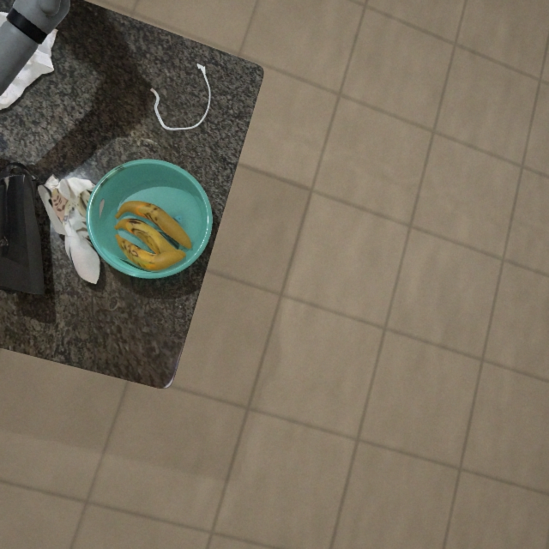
In this image, the depth of pixel (58, 5) is roughly 0.856 m.
The distance of the crumpled white cloth near (63, 203) from the banana near (171, 230) is about 0.233 m.
In camera coordinates, pixel (123, 205) has a depth of 1.153 m.
From where the picture was taken, the crumpled white cloth near (63, 203) is about 1.114 m away.
